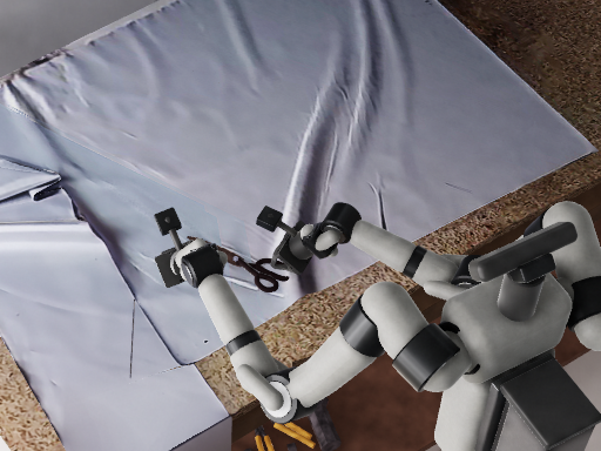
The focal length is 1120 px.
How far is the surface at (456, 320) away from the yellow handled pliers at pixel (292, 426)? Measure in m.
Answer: 1.15 metres
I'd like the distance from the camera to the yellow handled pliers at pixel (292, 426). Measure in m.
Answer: 2.82 metres
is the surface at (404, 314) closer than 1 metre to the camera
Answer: no
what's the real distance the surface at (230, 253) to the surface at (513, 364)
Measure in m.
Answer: 0.77 metres
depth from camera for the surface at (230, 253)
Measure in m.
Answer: 2.39 metres
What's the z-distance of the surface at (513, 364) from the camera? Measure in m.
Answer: 1.82 metres
